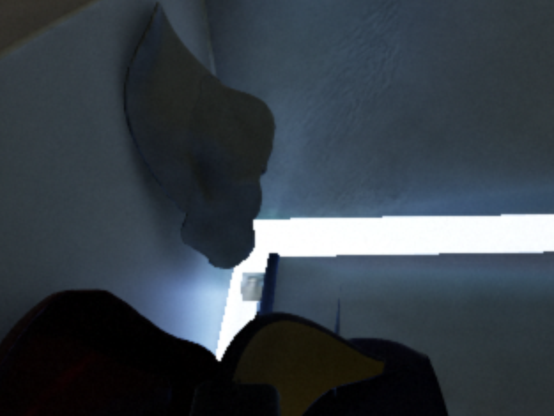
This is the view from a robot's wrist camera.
[INFO] the spot at pixel column 179, row 181 camera range: 45 cm
[INFO] the grey curved sheet at column 200, row 167 depth: 47 cm
[INFO] the spot at pixel column 275, row 275 camera distance: 77 cm
[INFO] the spot at pixel column 383, row 347 depth value: 23 cm
[INFO] viewer distance to the spot at pixel column 404, row 372: 27 cm
